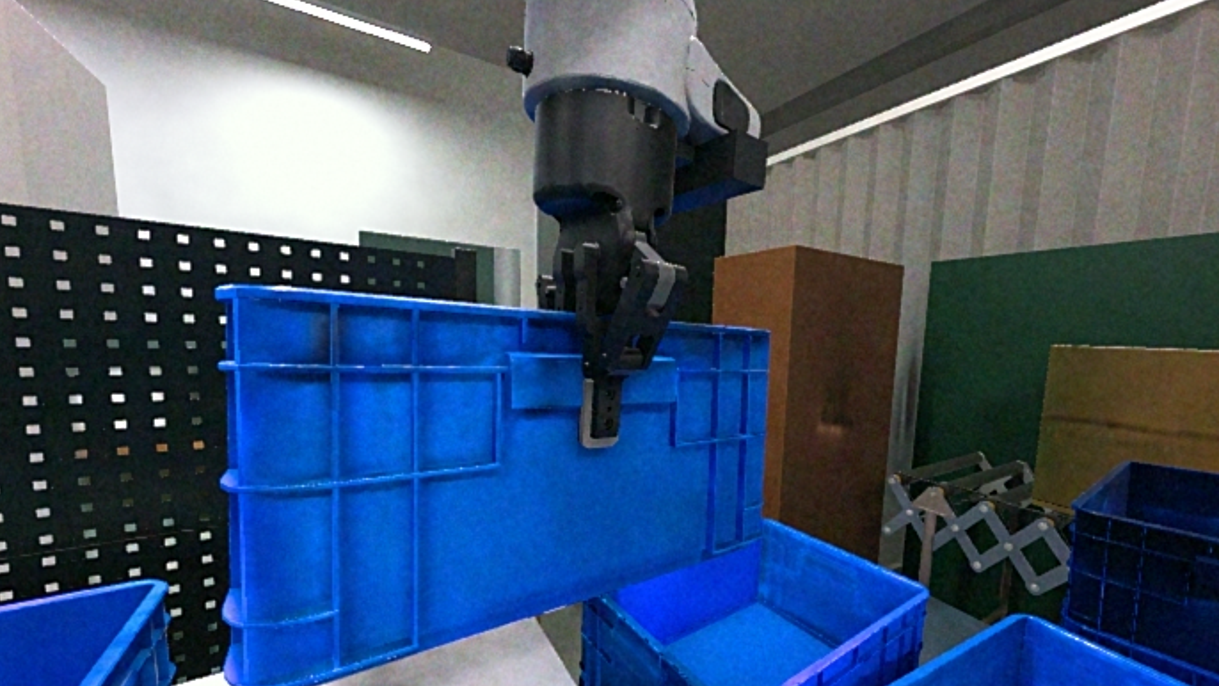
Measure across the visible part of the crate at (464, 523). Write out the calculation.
Physical size ~ 29.3 cm
Opposite edges: (224, 490), (760, 512)
Size in the image = sqrt((760 - 224)**2 + (512 - 490)**2) = 536 px
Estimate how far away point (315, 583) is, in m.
0.194
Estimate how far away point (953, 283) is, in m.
1.702
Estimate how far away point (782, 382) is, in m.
1.254
